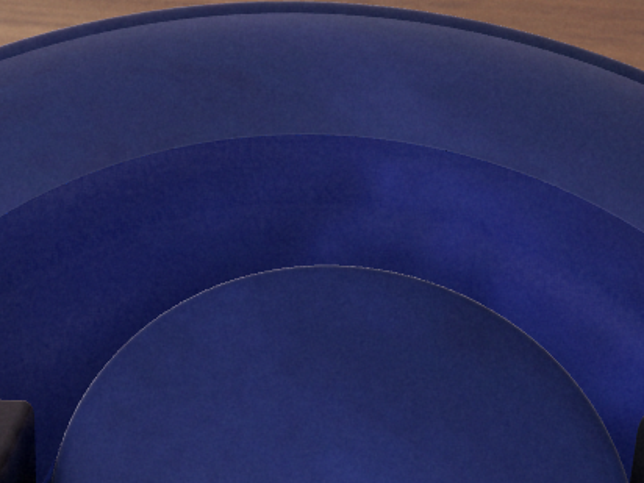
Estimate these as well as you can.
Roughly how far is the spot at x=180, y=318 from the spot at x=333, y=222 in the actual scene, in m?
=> approximately 0.031 m
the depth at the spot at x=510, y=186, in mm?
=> approximately 138 mm
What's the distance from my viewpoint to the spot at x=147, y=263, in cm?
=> approximately 13.1 cm
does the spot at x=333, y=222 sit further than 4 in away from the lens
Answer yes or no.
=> yes
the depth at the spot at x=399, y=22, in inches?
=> approximately 6.3 in
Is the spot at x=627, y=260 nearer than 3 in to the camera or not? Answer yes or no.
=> no
